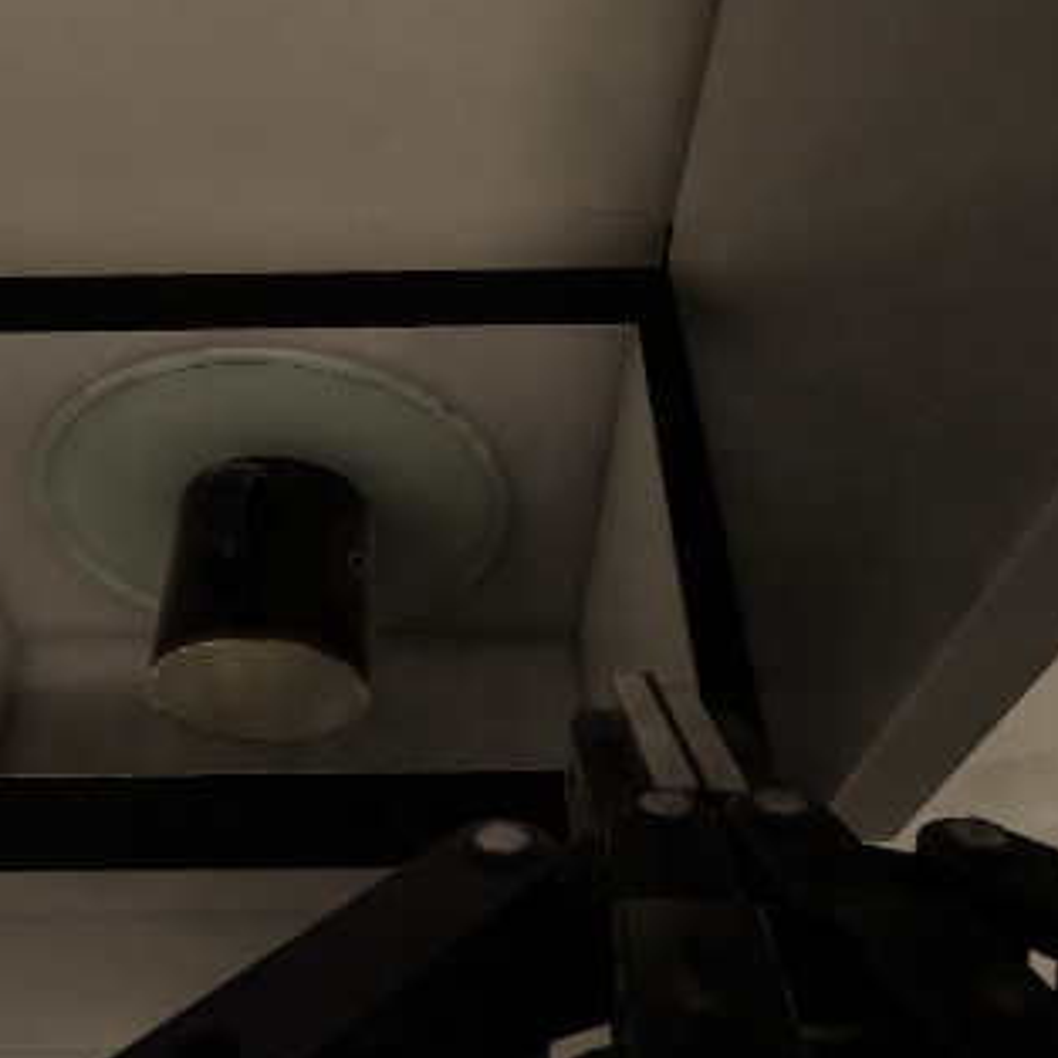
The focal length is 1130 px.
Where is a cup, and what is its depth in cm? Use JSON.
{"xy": [278, 677], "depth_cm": 50.2}
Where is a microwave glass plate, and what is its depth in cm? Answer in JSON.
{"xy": [116, 518], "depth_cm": 51.2}
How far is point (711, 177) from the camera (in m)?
0.373
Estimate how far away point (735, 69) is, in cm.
34.5
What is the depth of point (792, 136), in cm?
29.2
